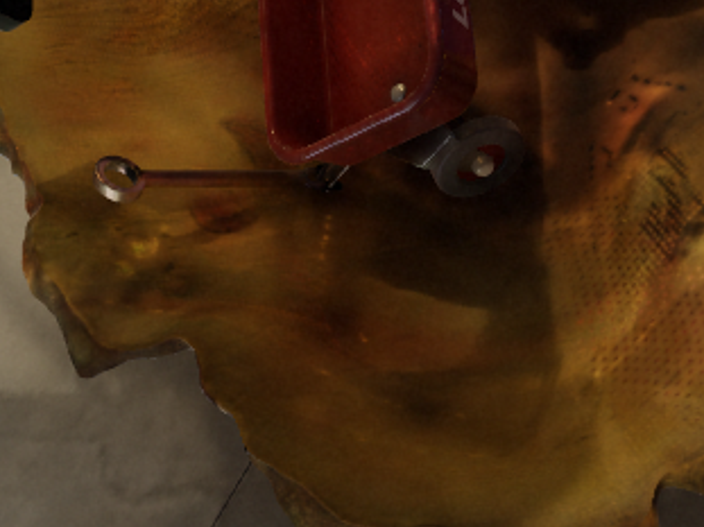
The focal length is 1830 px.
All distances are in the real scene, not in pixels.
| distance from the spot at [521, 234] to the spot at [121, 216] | 8.9 centimetres |
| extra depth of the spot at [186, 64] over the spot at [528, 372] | 6.3 centimetres |
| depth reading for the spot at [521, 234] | 40.1 centimetres |
